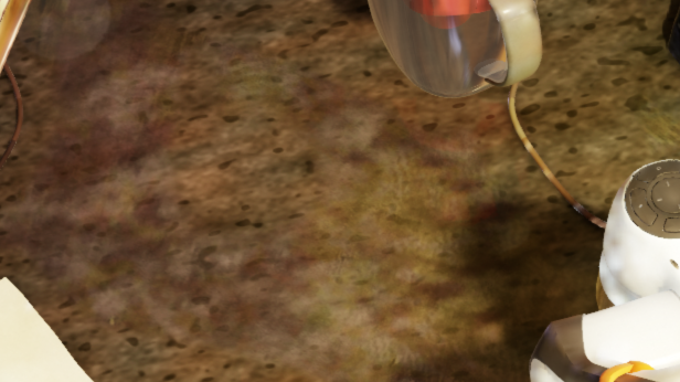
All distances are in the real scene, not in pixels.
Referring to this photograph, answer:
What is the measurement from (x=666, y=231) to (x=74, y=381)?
2.011ft

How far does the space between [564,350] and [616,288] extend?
0.127 metres

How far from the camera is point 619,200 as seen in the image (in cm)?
169.2

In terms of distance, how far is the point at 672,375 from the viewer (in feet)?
4.999

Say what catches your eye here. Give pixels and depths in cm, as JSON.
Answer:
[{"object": "power cord", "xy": [554, 180], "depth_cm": 210.8}]

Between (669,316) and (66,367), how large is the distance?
1.995 feet

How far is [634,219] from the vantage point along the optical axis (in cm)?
167.6

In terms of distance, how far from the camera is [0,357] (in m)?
2.062

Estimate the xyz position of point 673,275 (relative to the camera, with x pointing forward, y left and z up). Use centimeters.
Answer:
(167.8, -23.6, -6.0)

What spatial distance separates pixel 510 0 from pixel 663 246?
0.338m

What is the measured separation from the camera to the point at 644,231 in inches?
65.80

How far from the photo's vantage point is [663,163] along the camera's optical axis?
67.00 inches

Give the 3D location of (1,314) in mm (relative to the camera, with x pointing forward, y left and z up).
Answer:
(2079, 297, -108)

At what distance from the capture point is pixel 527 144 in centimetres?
212.6

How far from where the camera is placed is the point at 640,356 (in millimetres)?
1659
